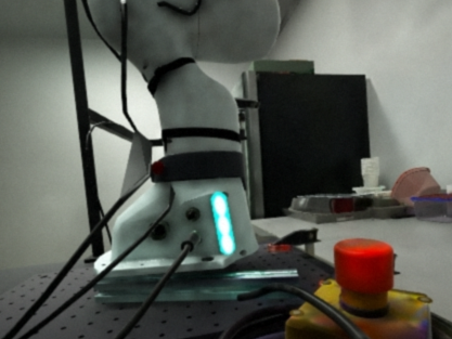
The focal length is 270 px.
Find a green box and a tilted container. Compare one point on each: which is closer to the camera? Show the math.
Green box: at (278, 66), depth ≈ 162.1 cm
Tilted container: at (422, 184), depth ≈ 104.5 cm
Comparison: 104.5 < 162.1
Closer to the camera: tilted container
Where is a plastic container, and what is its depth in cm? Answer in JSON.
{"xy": [430, 208], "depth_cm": 95.9}
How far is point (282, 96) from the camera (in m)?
1.465
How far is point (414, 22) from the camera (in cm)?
123.8
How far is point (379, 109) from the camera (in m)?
1.500
